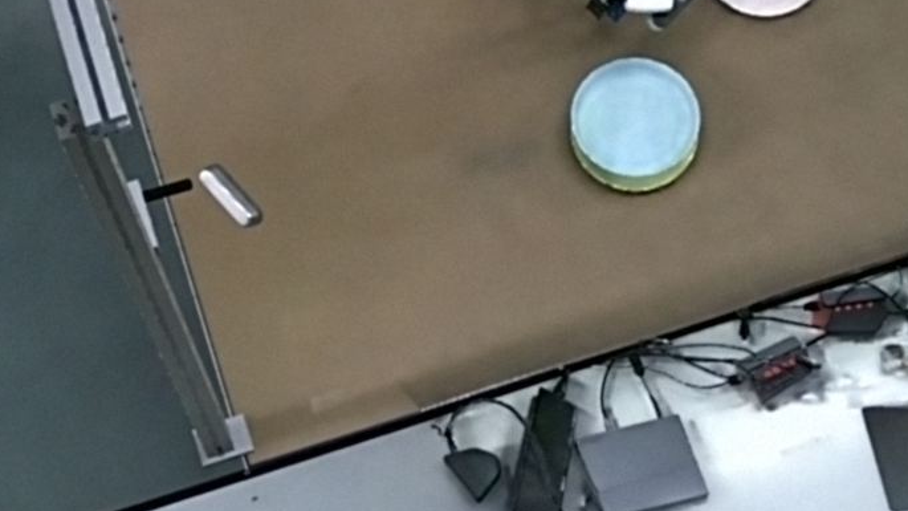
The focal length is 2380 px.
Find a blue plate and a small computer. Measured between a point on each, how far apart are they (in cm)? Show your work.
Blue plate: at (622, 109), depth ≈ 350.5 cm
Small computer: at (621, 479), depth ≈ 332.5 cm
Offset across the image ≈ 51.5 cm
Depth offset = 350.5 - 332.5 = 18.0 cm
Distance = sqrt(offset across the image^2 + depth offset^2) = sqrt(51.5^2 + 18.0^2) = 54.6 cm
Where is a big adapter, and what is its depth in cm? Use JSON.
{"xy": [553, 417], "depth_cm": 335.0}
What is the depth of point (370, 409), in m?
3.400
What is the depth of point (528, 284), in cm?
346.3
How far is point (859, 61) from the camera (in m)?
3.577
